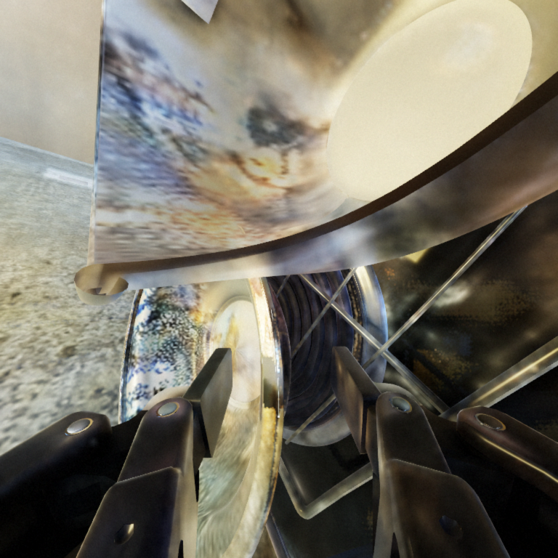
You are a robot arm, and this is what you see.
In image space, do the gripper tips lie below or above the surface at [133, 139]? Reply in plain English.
The gripper tips appear below the surface at [133, 139] in the shot.
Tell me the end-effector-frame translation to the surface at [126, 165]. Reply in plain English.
76 mm left, 97 mm up and 7 mm forward in the gripper frame.
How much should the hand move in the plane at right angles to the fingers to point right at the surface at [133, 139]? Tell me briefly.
Correction is 77 mm left and 113 mm up.
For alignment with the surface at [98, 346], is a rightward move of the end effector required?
Nope.
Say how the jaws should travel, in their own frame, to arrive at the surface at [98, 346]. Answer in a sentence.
The gripper should go 271 mm left, 80 mm down and 195 mm forward.
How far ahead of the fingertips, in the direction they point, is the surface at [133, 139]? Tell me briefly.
Estimated 15 mm.
